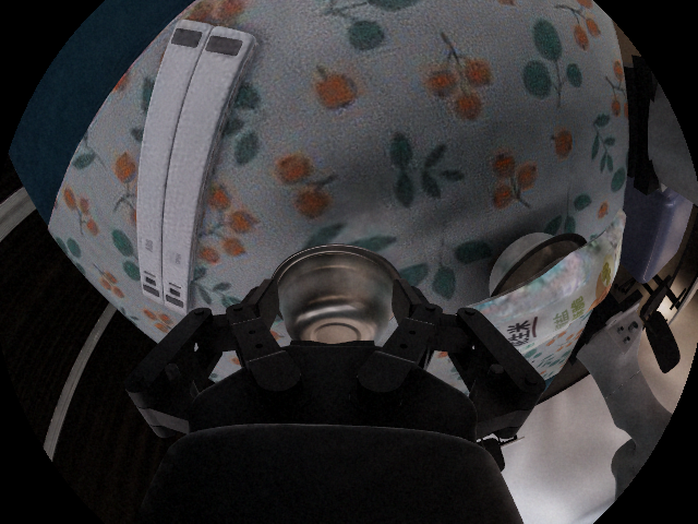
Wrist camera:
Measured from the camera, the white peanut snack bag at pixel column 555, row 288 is 133 millimetres away.
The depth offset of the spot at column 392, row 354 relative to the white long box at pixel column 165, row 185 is -71 millimetres.
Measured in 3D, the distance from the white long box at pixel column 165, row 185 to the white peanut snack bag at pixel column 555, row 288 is 294 millimetres.
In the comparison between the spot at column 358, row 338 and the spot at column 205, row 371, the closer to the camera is the spot at column 205, row 371.
